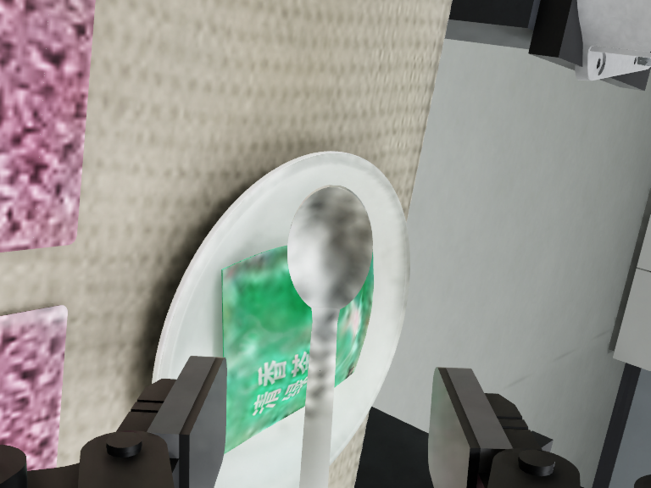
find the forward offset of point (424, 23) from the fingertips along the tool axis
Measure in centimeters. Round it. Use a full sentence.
The approach-axis offset between the TCP and point (424, 23) is 29 cm.
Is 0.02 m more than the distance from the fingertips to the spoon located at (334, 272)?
No
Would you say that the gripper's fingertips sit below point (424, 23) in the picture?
Yes.
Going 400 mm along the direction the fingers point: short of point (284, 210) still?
No
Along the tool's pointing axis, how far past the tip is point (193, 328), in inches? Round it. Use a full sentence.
To be level with point (193, 328), the gripper must still advance 7 in.
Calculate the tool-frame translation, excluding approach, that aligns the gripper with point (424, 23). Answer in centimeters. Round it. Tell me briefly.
Shift 5 cm to the right and 9 cm up.
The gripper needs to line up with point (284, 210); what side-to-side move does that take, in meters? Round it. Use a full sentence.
For the fingers to line up with point (284, 210), the hand should shift 0.02 m to the left.
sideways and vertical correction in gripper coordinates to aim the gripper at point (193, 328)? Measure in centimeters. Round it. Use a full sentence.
The gripper should go 6 cm to the left and 4 cm down.
